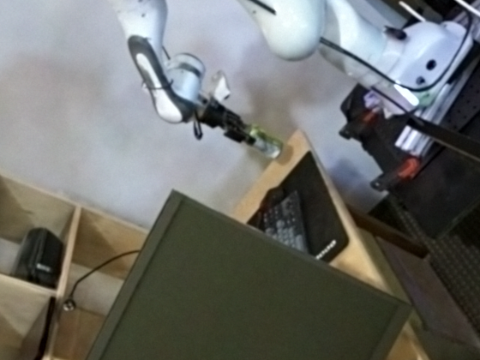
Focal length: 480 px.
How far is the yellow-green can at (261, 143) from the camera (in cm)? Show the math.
Actual size ≈ 6.2 cm
Endpoints: (257, 151), (268, 132)
Size in pixels = √((268 − 257)² + (151 − 132)²) = 22 px
Depth = focal length × actual size / size in pixels = 480 × 6.2 / 22 = 135.3 cm
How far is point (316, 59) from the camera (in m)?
1.752
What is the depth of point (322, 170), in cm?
133.9
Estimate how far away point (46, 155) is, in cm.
185.2
